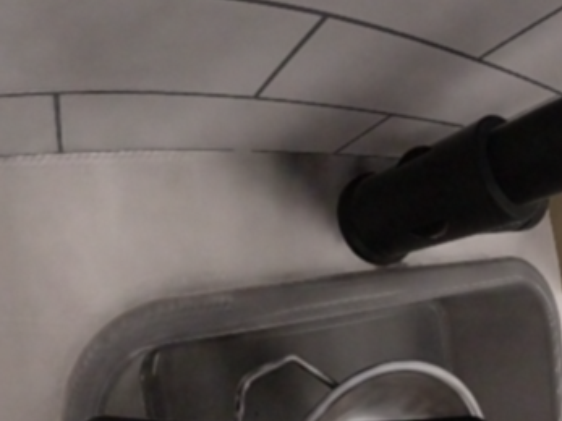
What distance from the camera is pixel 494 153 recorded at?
0.10 meters

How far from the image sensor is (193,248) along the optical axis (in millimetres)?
135

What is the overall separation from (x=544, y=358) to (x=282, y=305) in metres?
0.17

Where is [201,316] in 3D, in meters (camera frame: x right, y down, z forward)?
(-0.023, 0.031, 0.125)

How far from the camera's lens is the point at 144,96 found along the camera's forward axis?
104 mm

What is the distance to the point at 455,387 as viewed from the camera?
15.7cm

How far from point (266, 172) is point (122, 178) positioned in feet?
0.16

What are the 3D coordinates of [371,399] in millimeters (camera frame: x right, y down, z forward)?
(38, 78, 167)

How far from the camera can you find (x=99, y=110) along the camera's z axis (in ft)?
0.35

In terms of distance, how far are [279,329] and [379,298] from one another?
6.9cm

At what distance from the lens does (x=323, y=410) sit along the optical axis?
0.14m

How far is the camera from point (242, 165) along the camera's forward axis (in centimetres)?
15.0

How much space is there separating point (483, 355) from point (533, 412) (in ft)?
0.15

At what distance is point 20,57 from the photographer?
7.6 cm

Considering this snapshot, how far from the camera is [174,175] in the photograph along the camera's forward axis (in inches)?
5.47

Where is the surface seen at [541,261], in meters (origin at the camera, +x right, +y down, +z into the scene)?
(0.147, 0.026, 0.217)

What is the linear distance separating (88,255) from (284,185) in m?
0.07

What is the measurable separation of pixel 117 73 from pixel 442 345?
23.9 centimetres
